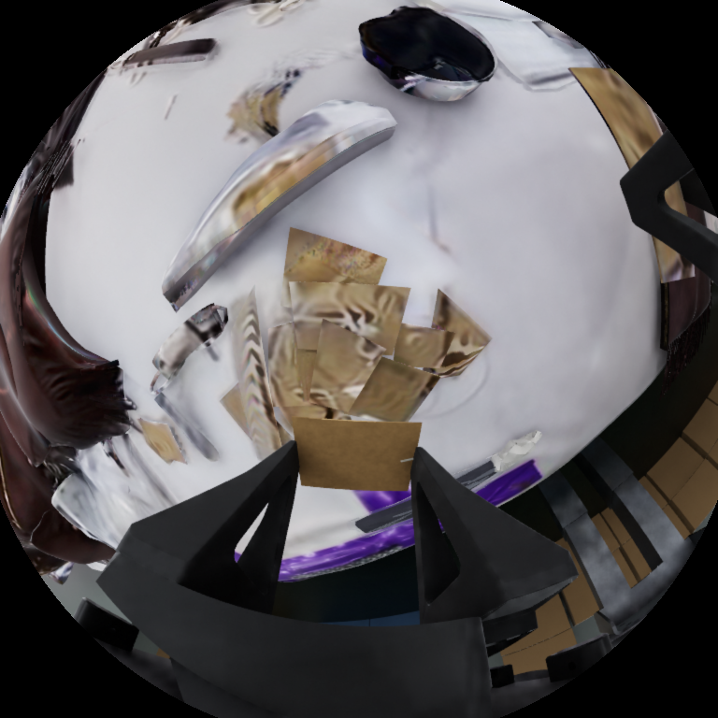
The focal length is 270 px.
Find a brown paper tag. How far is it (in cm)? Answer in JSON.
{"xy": [346, 451], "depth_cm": 10.4}
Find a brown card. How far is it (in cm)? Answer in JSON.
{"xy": [337, 389], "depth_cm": 18.2}
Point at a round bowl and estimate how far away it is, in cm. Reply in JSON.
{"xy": [426, 83], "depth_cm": 9.2}
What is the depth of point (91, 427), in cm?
18.3
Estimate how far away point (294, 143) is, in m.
0.11
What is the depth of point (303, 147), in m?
0.11
